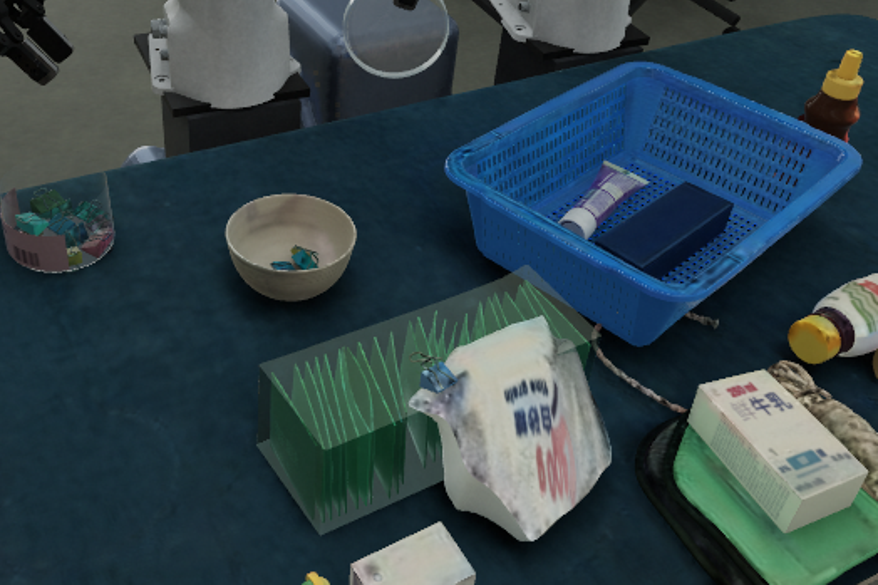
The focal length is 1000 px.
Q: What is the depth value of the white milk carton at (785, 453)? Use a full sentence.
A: The white milk carton at (785, 453) appears at a camera distance of 0.709 metres.
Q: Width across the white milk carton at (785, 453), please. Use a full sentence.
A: The width across the white milk carton at (785, 453) works out to 0.075 metres.
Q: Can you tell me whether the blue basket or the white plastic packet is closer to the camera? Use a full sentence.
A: Between the blue basket and the white plastic packet, the lens is nearest to the white plastic packet.
